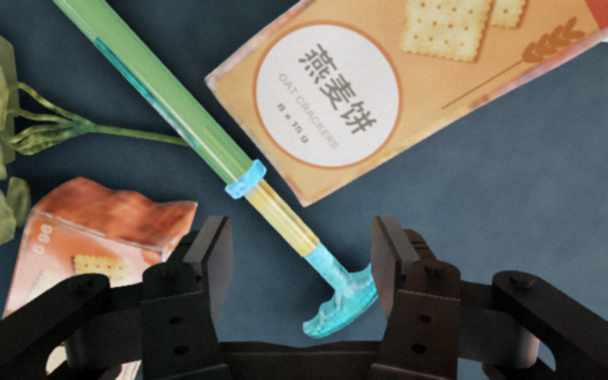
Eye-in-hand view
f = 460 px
**Along the viewing direction, how far away is the point at column 256, row 356? In cm, please. Digits only.**
8.2

**does the camera sit more than 47 centimetres from the point at column 344, row 41**
no

**Pick the farther one: the point at column 191, row 335 or the point at column 518, row 36.**
point at column 518, row 36

